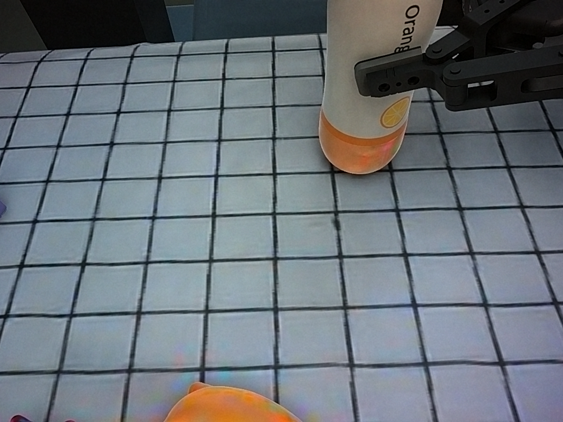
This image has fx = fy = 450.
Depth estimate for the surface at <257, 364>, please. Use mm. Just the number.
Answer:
291
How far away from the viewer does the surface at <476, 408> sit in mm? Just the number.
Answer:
275
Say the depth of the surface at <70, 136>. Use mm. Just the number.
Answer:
394
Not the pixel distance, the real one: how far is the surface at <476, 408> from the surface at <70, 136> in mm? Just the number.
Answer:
377
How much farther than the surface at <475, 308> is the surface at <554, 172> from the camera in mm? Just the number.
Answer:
56
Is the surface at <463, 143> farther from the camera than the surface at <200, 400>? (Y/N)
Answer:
Y.
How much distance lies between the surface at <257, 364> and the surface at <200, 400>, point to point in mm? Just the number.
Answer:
66
